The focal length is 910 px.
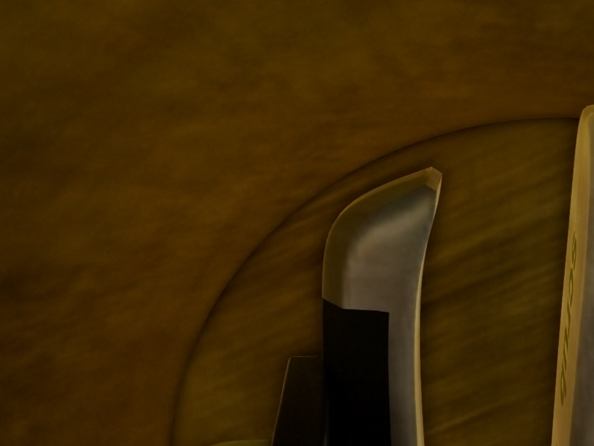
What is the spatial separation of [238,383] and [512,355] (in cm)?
5.4

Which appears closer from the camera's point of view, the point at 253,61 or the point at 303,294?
the point at 253,61

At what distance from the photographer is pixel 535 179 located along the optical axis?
166mm

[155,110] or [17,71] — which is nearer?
[17,71]

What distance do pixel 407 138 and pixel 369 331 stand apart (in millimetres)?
40

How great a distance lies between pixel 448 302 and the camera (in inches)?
6.83

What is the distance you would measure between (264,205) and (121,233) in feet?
0.099

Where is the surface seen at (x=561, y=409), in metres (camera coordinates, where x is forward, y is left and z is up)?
(0.145, -0.042, -0.030)

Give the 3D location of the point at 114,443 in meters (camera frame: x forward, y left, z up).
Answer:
(0.170, 0.034, -0.041)

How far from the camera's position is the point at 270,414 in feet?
0.594

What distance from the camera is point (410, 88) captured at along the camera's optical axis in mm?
147

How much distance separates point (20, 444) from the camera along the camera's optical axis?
0.150 meters

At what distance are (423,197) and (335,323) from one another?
0.085 ft

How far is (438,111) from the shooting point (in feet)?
0.515

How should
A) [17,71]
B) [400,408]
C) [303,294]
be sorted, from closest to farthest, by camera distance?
[17,71], [400,408], [303,294]

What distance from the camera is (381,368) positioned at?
14.3cm

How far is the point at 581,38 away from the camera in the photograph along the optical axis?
13.9cm

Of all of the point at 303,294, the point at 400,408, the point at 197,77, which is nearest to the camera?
the point at 197,77

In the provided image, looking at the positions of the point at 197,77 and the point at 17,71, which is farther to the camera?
the point at 197,77

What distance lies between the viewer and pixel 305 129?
0.148 meters

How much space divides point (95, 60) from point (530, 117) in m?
0.087

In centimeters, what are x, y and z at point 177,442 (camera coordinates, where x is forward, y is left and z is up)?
(18.4, 2.4, -4.4)

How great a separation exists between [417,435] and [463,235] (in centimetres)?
4.1
